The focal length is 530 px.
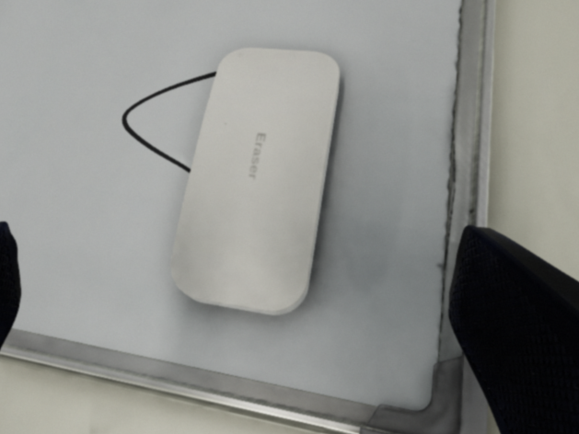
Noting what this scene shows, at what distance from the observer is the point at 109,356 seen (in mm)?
237

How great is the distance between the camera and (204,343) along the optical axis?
23.8 cm

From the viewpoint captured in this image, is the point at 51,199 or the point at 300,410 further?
the point at 51,199

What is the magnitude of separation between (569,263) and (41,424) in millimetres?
256

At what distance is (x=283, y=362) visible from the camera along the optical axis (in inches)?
9.17

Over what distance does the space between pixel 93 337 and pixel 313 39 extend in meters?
0.192

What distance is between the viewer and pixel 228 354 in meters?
0.235

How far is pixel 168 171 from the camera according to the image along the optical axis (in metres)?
0.268

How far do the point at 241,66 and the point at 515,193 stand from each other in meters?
0.146

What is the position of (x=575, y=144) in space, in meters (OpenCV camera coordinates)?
(0.138, -0.036, 0.274)

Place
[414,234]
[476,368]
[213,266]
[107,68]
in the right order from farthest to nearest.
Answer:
1. [107,68]
2. [414,234]
3. [213,266]
4. [476,368]

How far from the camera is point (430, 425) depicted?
22.0 centimetres

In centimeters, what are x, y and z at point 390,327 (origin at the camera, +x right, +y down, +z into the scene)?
(4.3, 4.8, 23.5)

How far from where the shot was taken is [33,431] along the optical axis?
242 mm

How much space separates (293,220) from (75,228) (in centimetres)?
11.6

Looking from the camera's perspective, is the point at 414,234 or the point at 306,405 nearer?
the point at 306,405

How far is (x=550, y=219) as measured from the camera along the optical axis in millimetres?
262
